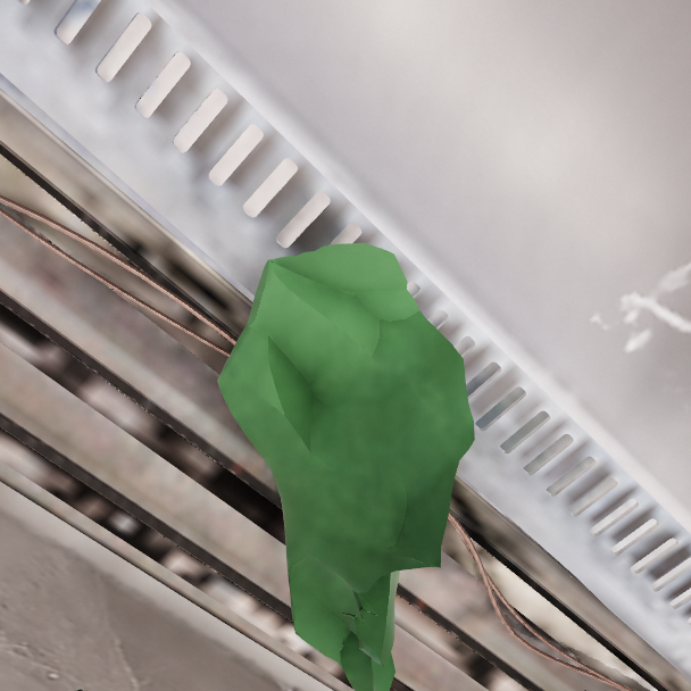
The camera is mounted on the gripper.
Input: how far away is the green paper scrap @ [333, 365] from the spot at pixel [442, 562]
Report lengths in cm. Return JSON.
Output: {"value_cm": 9.0}
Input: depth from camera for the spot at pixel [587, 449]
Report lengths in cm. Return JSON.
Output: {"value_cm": 19.2}
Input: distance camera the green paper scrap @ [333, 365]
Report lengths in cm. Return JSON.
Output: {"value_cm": 14.9}
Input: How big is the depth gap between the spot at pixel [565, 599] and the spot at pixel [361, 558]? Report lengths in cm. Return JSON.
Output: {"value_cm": 8.1}
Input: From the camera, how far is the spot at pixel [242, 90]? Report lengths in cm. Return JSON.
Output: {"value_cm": 15.3}
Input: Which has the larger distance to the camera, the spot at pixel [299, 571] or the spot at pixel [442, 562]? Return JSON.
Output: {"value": "spot at pixel [442, 562]"}
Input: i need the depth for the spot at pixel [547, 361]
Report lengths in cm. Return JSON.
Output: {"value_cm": 18.0}
